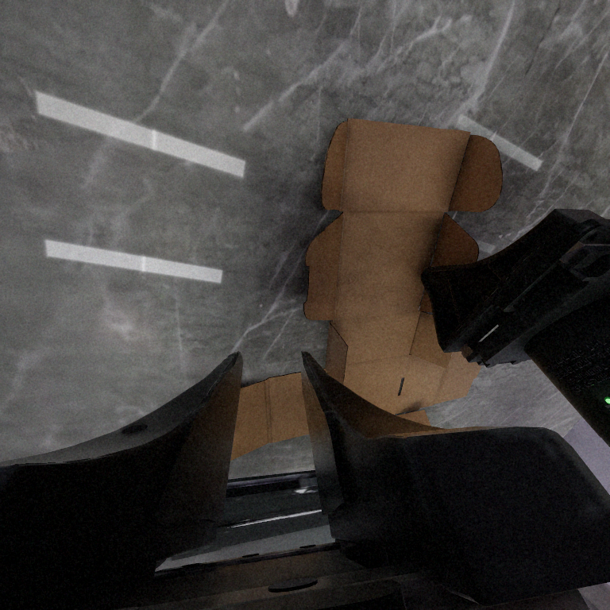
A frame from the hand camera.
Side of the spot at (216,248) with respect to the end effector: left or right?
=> Easy: left.
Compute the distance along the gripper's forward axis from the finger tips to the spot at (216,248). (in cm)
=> I'd say 8 centimeters.
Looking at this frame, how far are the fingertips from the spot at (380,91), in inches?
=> Approximately 7 inches.
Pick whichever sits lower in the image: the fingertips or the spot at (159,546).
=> In the image, the spot at (159,546) appears lower than the fingertips.
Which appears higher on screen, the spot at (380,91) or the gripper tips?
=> In the image, the spot at (380,91) appears higher than the gripper tips.
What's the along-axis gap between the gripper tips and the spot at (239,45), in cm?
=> The spot at (239,45) is 13 centimeters ahead.
